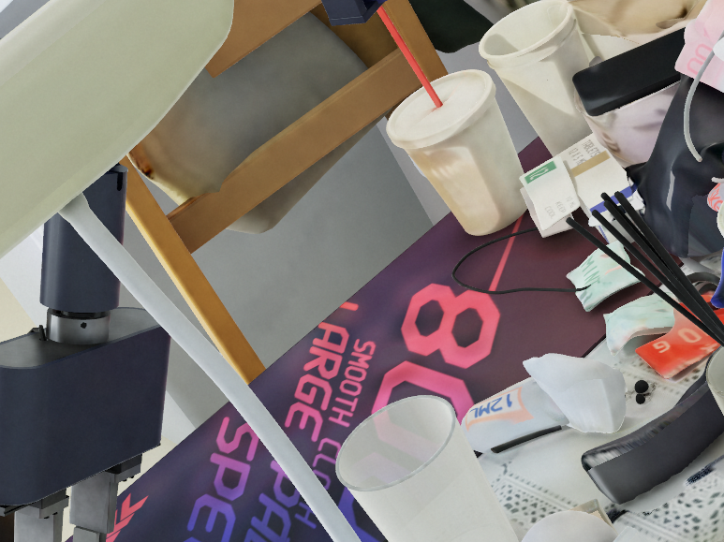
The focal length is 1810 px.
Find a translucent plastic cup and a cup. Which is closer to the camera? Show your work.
Translucent plastic cup: at (431, 474), depth ≈ 113.3 cm
Cup: at (441, 122), depth ≈ 151.0 cm
Comparison: 113.3 < 151.0
Answer: translucent plastic cup
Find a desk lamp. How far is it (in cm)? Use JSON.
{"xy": [93, 87], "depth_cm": 89.5}
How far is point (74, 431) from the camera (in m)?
1.063
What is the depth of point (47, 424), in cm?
103.6
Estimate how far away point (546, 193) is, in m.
1.498
